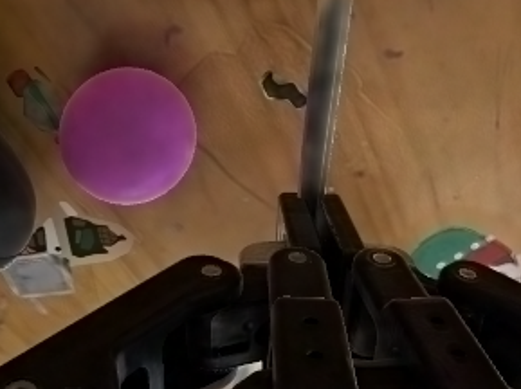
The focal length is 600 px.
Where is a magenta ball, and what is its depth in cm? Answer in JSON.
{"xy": [119, 155], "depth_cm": 18.8}
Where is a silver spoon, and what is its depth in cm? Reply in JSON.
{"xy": [321, 112], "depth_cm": 14.3}
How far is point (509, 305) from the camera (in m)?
0.111
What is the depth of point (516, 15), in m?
0.197
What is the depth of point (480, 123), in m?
0.231
